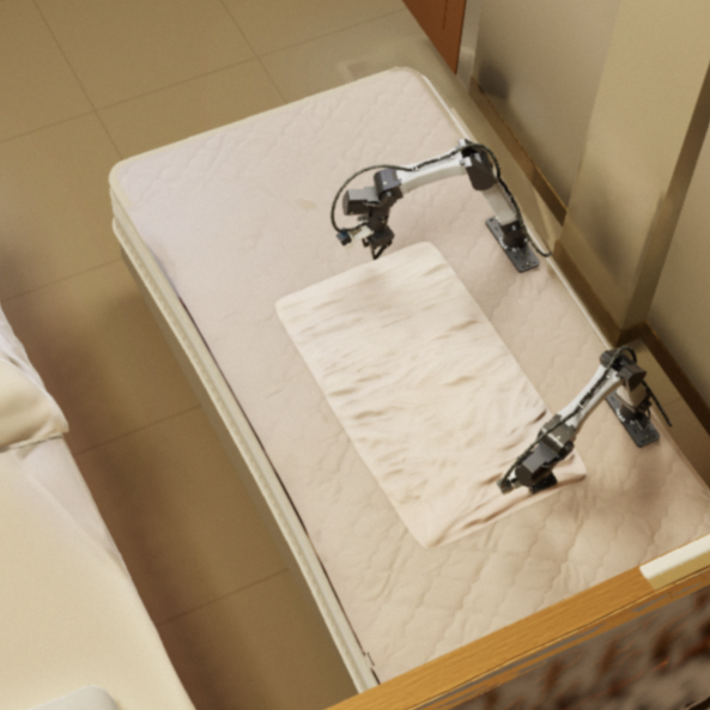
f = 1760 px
Query: Estimate, in the real 3D scene, the distance from the white cloth at x=414, y=360 to the surface at x=428, y=231. Answer in a sentence.
Result: Measured in 3D, the distance from the white cloth at x=414, y=360 to the surface at x=428, y=231 is 0.45 metres.
Query: Tell me the distance from the viewpoint to the white cloth at x=414, y=360. Answer in a sentence.
Result: The distance from the camera to the white cloth at x=414, y=360 comes out to 4.68 metres.
Query: Is the surface at x=553, y=675 set back farther from the camera than the surface at x=351, y=337? Return a boolean.
Result: False
Query: I'd like the distance from the camera to the surface at x=612, y=557. Answer in a sentence.
Result: Along the camera's viewing axis, the surface at x=612, y=557 is 4.42 metres out.
Query: I want to know how far the surface at x=325, y=570 is from the camera. Answer in a sentence.
Result: The distance from the camera to the surface at x=325, y=570 comes out to 4.36 metres.
Query: Find the depth of the surface at x=222, y=140. Answer in a sentence.
Result: The surface at x=222, y=140 sits 5.08 metres from the camera.
Query: camera to the surface at x=558, y=284 distance pls
Answer in a sentence.
Result: The camera sees the surface at x=558, y=284 at a depth of 4.89 metres.
